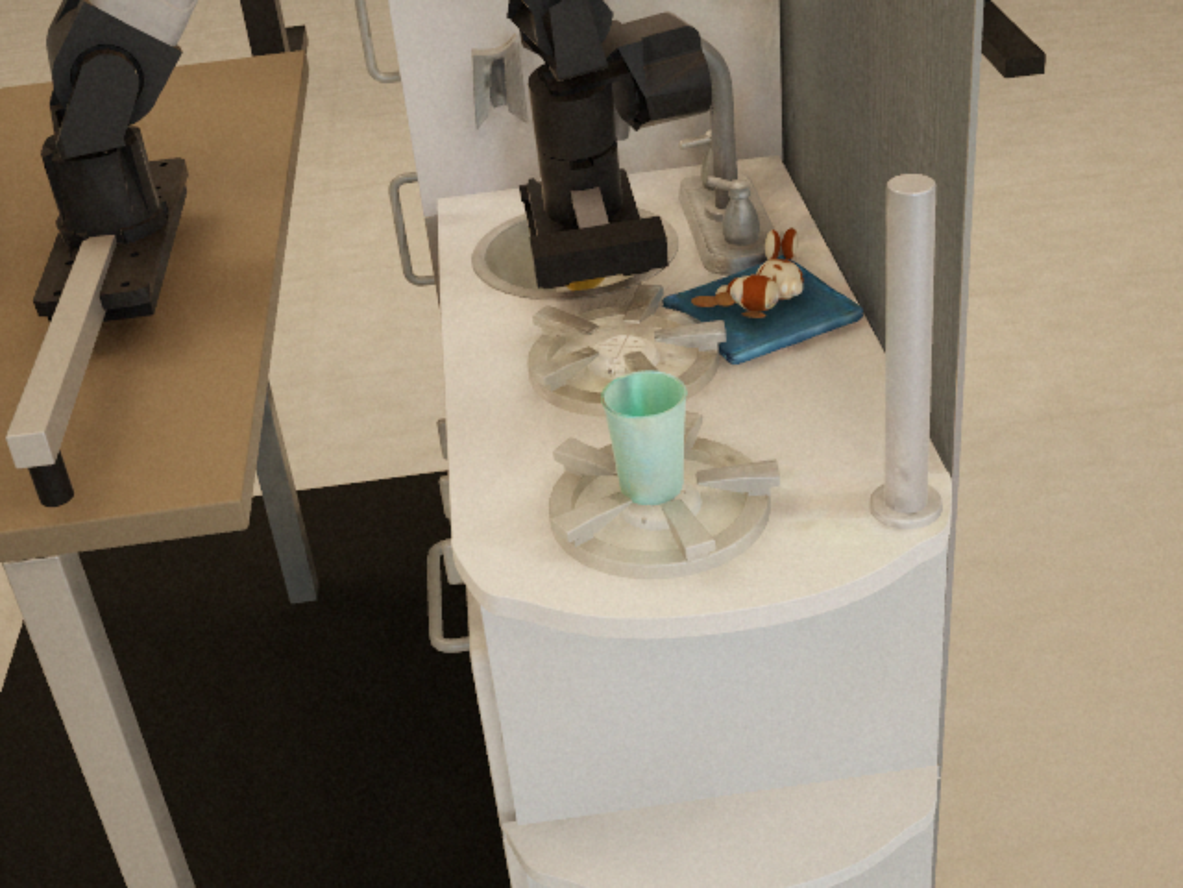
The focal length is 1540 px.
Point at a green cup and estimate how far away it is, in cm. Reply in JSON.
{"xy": [646, 474], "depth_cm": 88.0}
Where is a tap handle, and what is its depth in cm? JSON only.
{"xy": [740, 226], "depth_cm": 114.9}
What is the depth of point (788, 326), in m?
1.066
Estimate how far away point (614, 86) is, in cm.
107.4
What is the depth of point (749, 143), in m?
1.313
